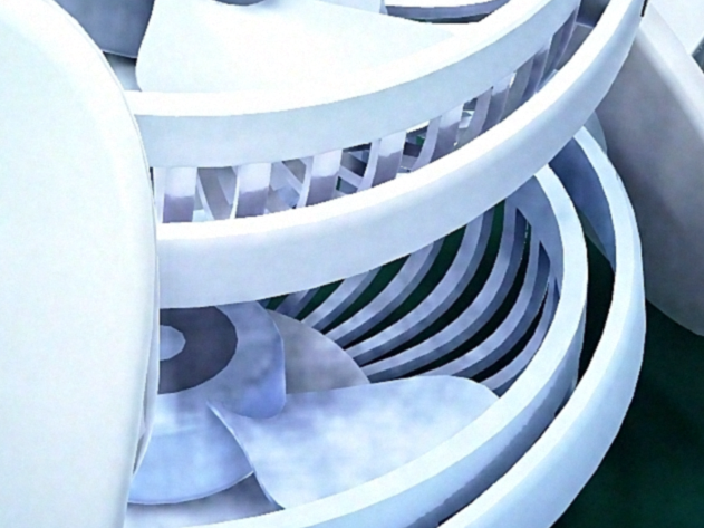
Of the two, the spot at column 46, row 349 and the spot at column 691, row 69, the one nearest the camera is the spot at column 46, row 349.
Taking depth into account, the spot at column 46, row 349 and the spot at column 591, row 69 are 0.105m apart.
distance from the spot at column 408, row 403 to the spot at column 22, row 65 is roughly 0.153m
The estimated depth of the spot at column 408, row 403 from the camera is 0.410m.
